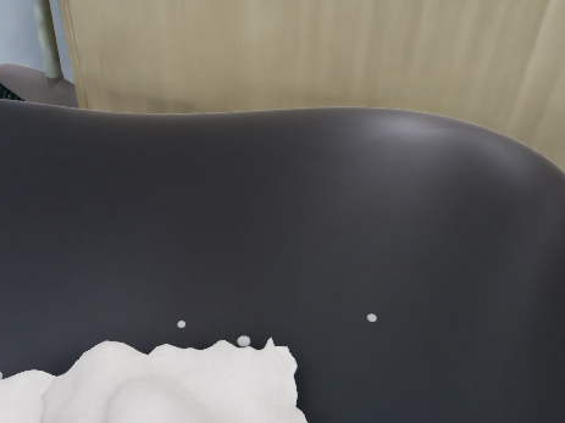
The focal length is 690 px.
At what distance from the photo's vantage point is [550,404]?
20.3cm

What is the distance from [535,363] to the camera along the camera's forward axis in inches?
8.27

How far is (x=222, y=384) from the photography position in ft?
0.600

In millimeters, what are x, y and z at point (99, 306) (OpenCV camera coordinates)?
(-57, 30, 210)

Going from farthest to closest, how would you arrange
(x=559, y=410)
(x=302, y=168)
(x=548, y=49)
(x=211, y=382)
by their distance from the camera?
1. (x=548, y=49)
2. (x=302, y=168)
3. (x=559, y=410)
4. (x=211, y=382)

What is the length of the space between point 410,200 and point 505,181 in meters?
0.041

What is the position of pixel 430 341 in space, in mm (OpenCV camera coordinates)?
(44, 39, 208)

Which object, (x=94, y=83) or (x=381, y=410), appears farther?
(x=94, y=83)

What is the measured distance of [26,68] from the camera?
80.5 centimetres

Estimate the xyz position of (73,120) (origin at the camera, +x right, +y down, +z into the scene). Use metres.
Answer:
(-0.089, -0.039, 0.288)

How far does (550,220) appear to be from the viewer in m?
0.254

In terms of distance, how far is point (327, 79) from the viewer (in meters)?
0.438

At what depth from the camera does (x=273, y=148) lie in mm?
273

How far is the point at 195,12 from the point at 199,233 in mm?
254

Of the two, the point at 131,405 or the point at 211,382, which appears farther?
the point at 211,382

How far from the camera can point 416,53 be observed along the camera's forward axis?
402mm

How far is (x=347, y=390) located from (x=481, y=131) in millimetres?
147

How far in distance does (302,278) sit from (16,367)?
3.59 inches

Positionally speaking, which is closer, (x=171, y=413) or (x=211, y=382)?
(x=171, y=413)

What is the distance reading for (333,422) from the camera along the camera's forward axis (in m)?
0.186

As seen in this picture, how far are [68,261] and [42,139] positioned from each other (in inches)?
2.87

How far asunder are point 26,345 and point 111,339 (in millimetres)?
25

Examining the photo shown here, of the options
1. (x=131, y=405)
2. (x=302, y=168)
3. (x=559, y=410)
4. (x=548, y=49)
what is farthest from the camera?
(x=548, y=49)
